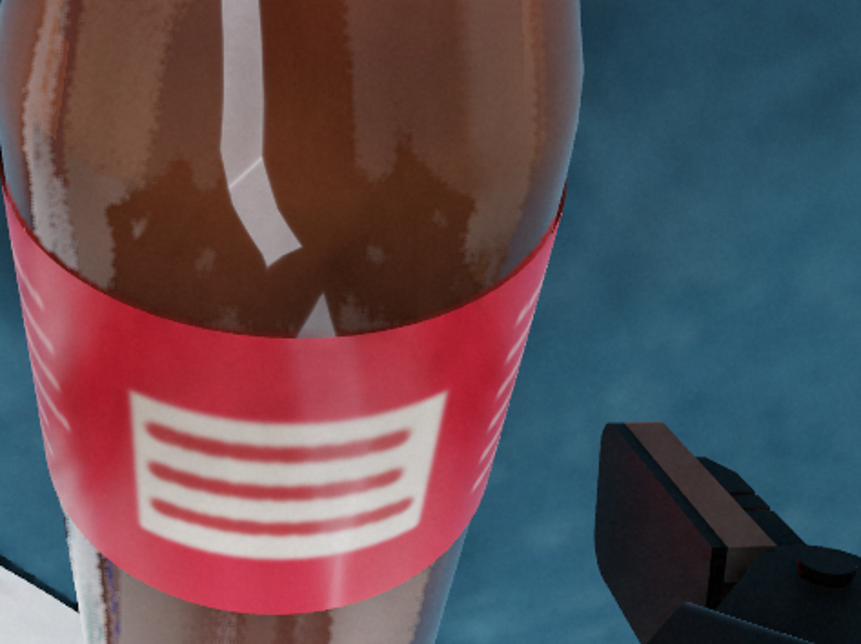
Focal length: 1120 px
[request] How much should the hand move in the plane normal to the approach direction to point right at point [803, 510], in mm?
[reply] 103 mm right / 32 mm down
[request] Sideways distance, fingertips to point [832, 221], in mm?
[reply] 83 mm right
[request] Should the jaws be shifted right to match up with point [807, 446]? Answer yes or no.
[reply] yes
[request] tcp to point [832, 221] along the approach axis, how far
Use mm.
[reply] 19 mm
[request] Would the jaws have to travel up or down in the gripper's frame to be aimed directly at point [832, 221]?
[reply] up
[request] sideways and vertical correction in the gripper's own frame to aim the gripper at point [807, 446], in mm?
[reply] 97 mm right / 15 mm down
